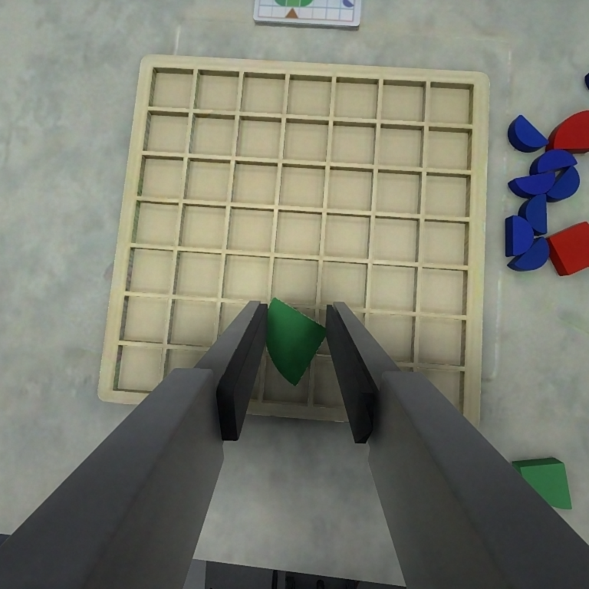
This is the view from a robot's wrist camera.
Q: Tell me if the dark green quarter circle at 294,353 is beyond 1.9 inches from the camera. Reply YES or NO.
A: YES
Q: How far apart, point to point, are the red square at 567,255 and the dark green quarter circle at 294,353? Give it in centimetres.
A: around 17.3 centimetres
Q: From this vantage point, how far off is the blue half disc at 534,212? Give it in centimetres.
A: around 12.3 centimetres
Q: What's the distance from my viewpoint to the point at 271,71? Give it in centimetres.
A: around 12.8 centimetres
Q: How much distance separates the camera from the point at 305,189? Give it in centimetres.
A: around 12.7 centimetres
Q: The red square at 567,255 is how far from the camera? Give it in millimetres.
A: around 121 millimetres
